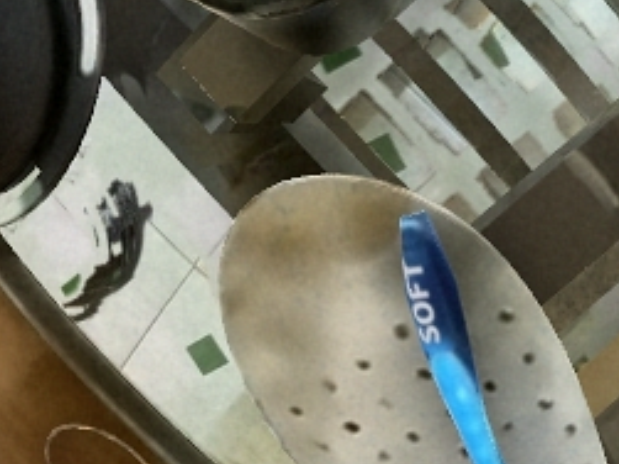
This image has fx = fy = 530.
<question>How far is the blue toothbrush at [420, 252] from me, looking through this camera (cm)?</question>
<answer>roughly 10.8 cm</answer>
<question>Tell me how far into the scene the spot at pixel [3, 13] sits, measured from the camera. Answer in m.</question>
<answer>roughly 0.123 m</answer>
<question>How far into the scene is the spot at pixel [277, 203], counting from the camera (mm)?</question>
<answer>roughly 121 mm</answer>
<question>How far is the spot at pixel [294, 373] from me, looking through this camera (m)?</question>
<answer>roughly 0.130 m</answer>
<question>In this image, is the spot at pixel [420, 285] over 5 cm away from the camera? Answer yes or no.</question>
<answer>yes</answer>
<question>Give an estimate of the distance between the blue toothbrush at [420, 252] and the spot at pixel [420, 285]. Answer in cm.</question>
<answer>roughly 0.7 cm</answer>
